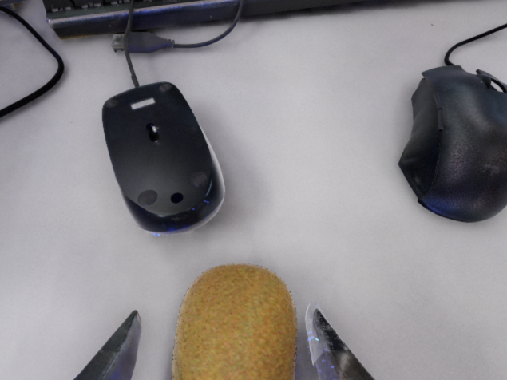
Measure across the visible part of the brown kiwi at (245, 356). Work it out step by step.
Real span: about 4.8 cm
Edge pixels: (172, 354), (296, 358)
Apparent span = sqrt((296 - 172)^2 + (358 - 354)^2) = 124 px
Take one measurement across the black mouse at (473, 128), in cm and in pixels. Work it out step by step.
Real span: about 10.0 cm
Edge pixels: (454, 220), (485, 71)
Apparent span = sqrt((485 - 454)^2 + (220 - 71)^2) = 152 px
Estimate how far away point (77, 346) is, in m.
0.138
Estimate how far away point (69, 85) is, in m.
0.203
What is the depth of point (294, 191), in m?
0.172
